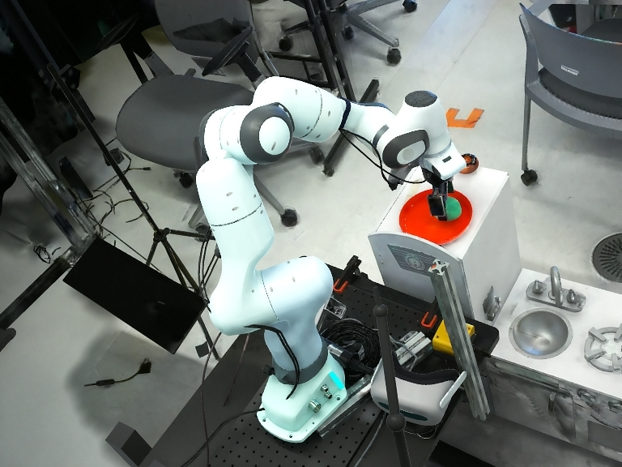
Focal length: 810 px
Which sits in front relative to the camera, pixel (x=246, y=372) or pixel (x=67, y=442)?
pixel (x=246, y=372)
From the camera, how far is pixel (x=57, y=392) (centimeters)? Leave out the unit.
309
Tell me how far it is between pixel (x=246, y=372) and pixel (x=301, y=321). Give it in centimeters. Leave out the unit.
45
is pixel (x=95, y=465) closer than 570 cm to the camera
yes
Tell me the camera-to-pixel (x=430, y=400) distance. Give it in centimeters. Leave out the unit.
167
